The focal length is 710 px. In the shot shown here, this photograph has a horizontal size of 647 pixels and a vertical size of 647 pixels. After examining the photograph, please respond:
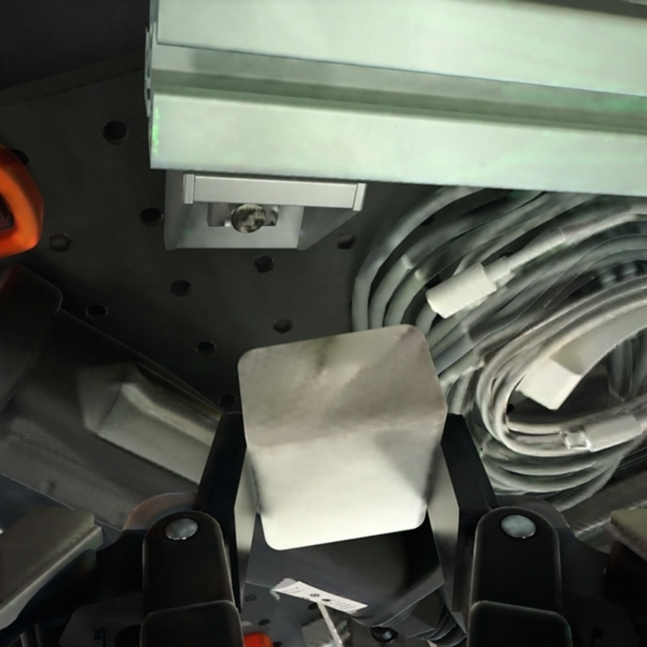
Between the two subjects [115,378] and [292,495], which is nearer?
[292,495]

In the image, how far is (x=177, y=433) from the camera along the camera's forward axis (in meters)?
0.180

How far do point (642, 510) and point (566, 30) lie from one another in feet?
0.306

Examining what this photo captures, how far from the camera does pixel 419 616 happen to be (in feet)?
0.825

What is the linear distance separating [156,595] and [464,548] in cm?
5.2

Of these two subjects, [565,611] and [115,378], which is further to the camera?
[115,378]

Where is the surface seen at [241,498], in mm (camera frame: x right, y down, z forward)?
(-15, 31, 127)

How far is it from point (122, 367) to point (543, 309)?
0.136m

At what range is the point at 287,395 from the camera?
133mm

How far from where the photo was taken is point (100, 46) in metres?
0.172

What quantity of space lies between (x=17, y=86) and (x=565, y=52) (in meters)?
0.127

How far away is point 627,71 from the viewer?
151 mm

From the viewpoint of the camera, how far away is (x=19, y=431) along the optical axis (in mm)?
170

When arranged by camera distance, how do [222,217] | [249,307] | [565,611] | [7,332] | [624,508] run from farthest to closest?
1. [624,508]
2. [249,307]
3. [222,217]
4. [7,332]
5. [565,611]

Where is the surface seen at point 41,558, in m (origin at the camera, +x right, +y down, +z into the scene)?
(-0.039, 0.032, 0.098)

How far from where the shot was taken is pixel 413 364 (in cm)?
13.7

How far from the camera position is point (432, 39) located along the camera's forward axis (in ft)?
0.448
